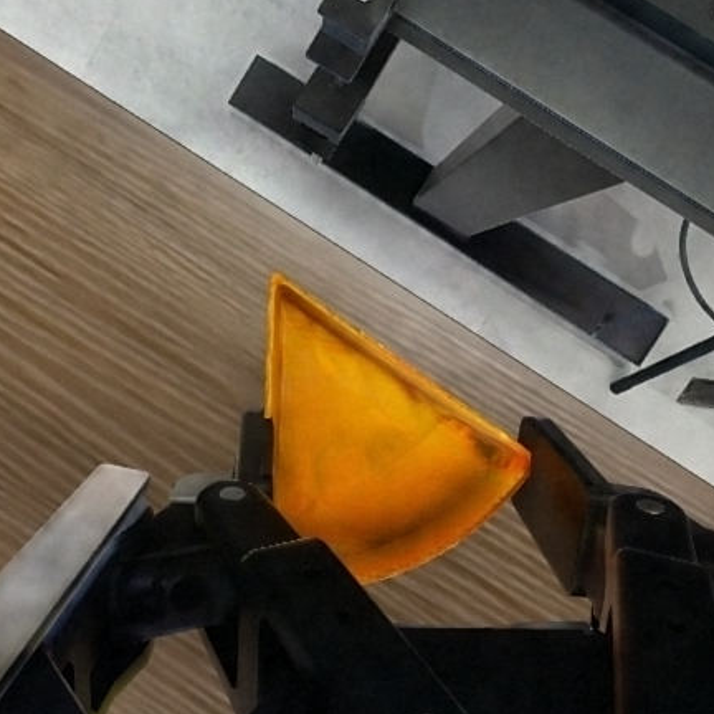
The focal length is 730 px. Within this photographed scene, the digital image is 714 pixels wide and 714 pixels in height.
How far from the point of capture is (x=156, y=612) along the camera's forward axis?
0.12 m

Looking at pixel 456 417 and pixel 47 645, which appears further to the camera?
pixel 456 417

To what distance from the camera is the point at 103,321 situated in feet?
0.81

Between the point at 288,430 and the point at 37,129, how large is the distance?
14.9 centimetres

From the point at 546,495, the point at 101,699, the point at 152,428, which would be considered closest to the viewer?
the point at 101,699

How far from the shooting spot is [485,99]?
94.6 cm

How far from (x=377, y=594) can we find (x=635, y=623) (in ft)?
0.58

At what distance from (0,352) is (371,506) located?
14.9 centimetres

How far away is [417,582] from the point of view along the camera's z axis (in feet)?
0.86

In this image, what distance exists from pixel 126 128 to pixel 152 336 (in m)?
0.07

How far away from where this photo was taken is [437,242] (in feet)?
3.14

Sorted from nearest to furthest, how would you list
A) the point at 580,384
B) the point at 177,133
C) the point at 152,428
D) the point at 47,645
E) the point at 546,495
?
the point at 47,645
the point at 546,495
the point at 152,428
the point at 177,133
the point at 580,384

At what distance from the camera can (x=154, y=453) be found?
251 mm

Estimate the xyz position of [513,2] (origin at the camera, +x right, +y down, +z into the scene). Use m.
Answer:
(0.051, -0.117, 0.245)

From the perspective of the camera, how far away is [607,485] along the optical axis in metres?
0.14

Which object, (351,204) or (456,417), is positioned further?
(351,204)

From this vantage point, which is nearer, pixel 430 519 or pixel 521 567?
pixel 430 519

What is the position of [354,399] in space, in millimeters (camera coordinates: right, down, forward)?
(-1, 10, 172)

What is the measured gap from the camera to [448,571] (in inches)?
10.40

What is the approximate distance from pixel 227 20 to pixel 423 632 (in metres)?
0.95

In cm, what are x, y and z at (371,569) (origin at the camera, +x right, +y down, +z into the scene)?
(0.3, 4.7, 16.7)

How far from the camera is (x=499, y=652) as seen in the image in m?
0.10

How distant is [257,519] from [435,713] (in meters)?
0.04
